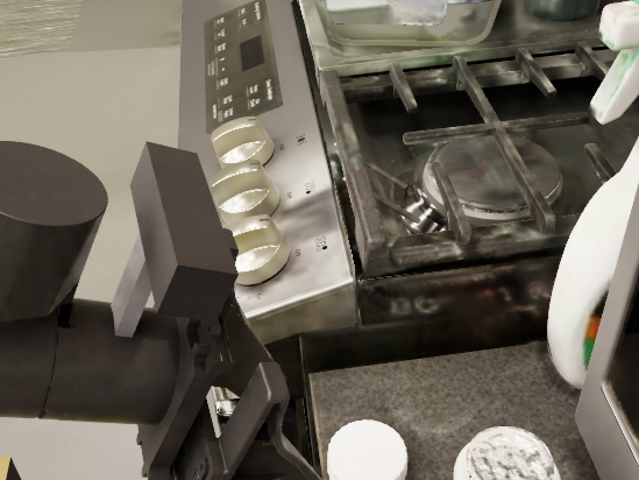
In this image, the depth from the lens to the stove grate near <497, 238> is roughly 20.8 inches.
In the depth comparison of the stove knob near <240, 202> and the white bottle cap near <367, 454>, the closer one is the white bottle cap.
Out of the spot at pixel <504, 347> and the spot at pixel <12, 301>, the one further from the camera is the spot at pixel <504, 347>.
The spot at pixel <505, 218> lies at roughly 23.7 inches from the camera.
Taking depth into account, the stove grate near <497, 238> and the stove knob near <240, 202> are 7.8 inches apart.
